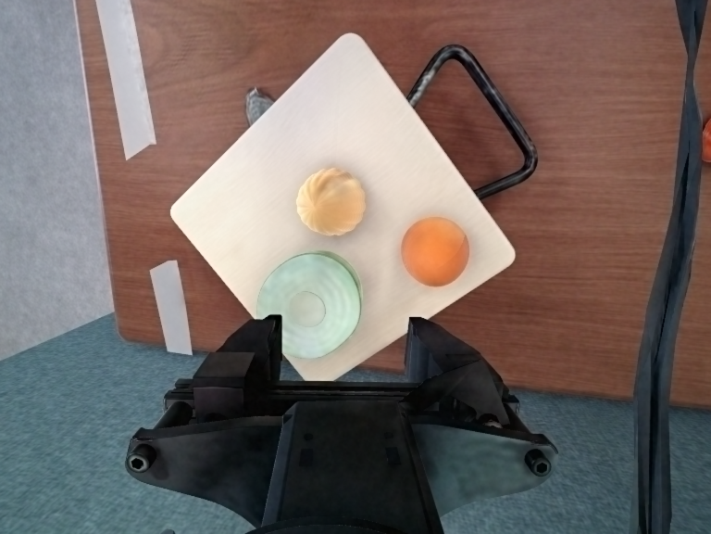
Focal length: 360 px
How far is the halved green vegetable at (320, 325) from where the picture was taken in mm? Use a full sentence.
The depth of the halved green vegetable at (320, 325) is 180 millimeters.

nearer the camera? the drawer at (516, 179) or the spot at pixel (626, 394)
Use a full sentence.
From the camera's viewpoint, the closer of the drawer at (516, 179) and the spot at pixel (626, 394) is the drawer at (516, 179).

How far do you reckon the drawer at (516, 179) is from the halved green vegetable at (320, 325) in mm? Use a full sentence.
The vector from the drawer at (516, 179) to the halved green vegetable at (320, 325) has a length of 160 millimeters.

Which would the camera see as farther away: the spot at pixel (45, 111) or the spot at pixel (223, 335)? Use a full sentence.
Checking the spot at pixel (45, 111) against the spot at pixel (223, 335), the farther from the camera turns out to be the spot at pixel (45, 111).

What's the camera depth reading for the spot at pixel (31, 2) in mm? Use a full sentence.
The z-distance from the camera to the spot at pixel (31, 2) is 983 millimeters.

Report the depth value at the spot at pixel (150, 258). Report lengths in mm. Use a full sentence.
Seen from the camera, the spot at pixel (150, 258) lies at a depth of 343 millimeters.

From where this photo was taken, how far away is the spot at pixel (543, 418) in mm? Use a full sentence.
The scene depth at the spot at pixel (543, 418) is 291 millimeters.

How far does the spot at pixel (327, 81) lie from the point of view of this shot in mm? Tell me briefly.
The spot at pixel (327, 81) sits 184 millimeters from the camera.

